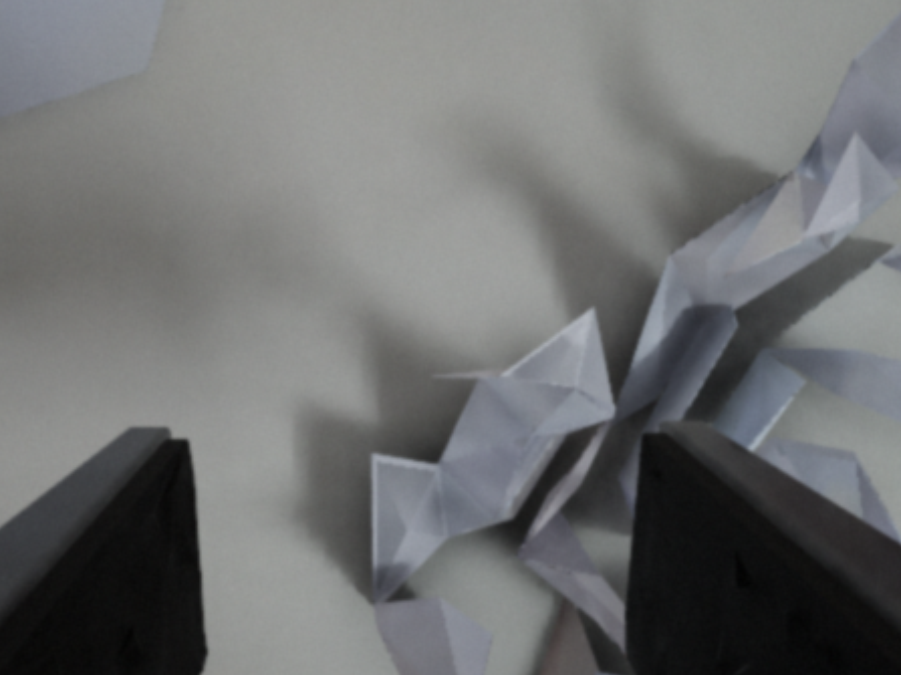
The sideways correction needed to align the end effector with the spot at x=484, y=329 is 0.020 meters to the right.
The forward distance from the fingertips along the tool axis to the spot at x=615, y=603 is 0.050 meters.
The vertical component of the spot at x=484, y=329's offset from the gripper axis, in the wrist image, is 0.003 meters up.
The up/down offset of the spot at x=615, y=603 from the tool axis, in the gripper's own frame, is 0.032 meters down.
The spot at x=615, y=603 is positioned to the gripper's right.
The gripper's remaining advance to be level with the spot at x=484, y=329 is 0.117 meters.
